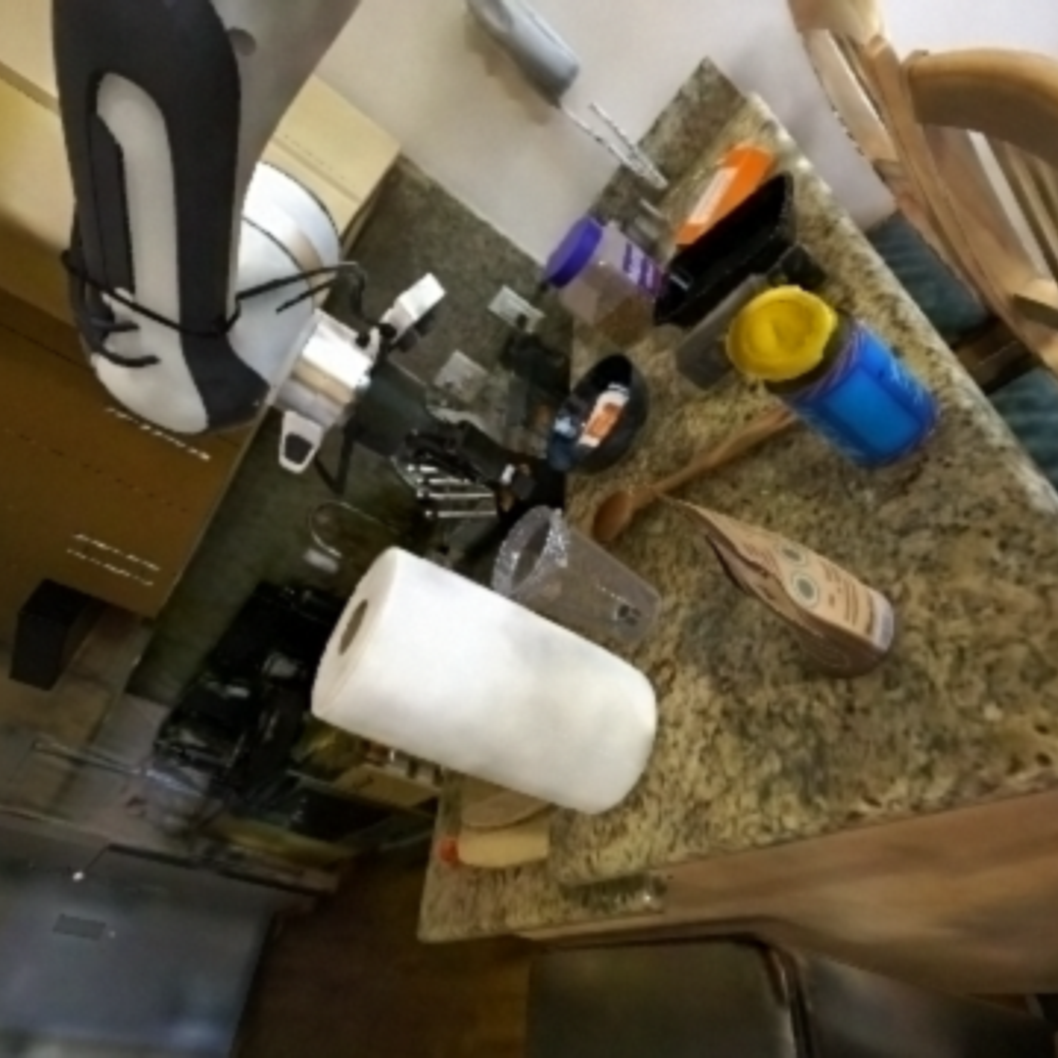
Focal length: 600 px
length estimate for the white paper towel roll located at <398, 668> = 30 centimeters
object width the yellow rubber duck located at <759, 348> = 7 centimeters
the white paper towel roll located at <398, 668> width across = 15 centimeters
measured distance the clear cup located at <565, 562> to the blue can located at <891, 424> = 28 centimeters
